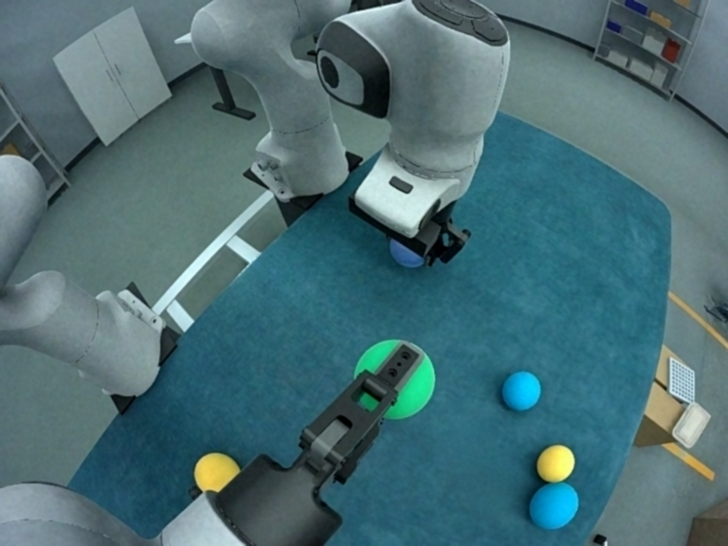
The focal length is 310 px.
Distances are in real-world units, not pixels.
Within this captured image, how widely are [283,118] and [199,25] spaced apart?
0.677ft

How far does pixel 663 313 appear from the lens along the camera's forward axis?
393 millimetres

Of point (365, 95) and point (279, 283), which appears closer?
point (365, 95)

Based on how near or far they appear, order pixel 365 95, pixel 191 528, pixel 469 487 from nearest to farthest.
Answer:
1. pixel 191 528
2. pixel 365 95
3. pixel 469 487

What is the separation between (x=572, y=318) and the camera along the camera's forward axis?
1.364ft

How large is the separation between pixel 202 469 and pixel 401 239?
35.7 cm

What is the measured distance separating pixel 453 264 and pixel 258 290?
314mm

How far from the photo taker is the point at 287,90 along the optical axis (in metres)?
0.396

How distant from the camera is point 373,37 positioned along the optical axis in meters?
0.192

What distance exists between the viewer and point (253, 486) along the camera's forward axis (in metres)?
0.145

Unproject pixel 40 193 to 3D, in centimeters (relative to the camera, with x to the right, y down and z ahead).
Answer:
(-34.9, -8.5, 20.2)

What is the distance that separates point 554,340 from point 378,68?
423 millimetres

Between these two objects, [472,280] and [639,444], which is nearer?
[472,280]

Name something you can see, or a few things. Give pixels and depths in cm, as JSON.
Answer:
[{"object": "large blue ball", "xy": [544, 507], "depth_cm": 25.0}, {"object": "small yellow ball", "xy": [559, 460], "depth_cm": 27.9}, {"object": "small blue ball", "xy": [522, 385], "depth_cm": 33.3}, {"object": "plastic container", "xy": [683, 424], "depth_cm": 57.5}, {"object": "white grid panel", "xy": [684, 388], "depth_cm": 65.8}]

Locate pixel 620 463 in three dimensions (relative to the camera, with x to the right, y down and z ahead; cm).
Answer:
(37.5, 27.8, 29.1)

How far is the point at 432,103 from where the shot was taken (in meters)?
0.193

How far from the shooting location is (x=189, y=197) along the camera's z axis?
1693 mm

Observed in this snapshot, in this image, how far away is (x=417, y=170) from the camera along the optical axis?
25.7cm
